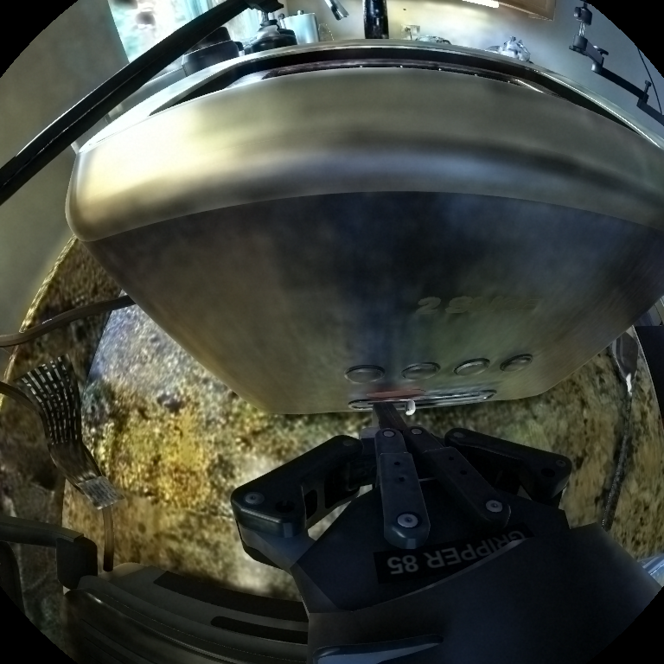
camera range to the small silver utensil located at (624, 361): 18.5 cm
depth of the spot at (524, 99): 3.3 cm
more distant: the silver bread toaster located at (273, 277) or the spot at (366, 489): the spot at (366, 489)
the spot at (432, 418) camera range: 19.4 cm
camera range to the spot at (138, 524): 16.5 cm
